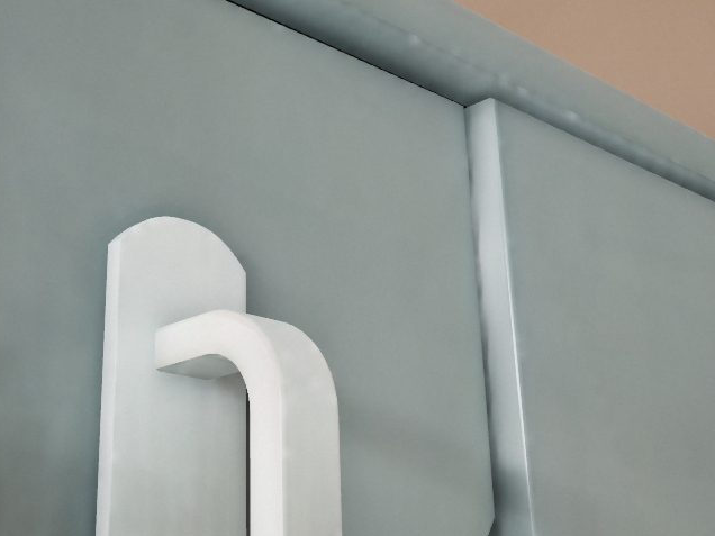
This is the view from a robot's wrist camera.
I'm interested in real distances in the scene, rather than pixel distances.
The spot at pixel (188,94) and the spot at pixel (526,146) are 0.102 metres apart.
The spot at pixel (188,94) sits 0.221 metres from the camera.
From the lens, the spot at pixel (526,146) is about 0.290 metres away.
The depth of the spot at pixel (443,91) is 0.286 metres.
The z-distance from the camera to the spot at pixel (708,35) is 0.436 metres.
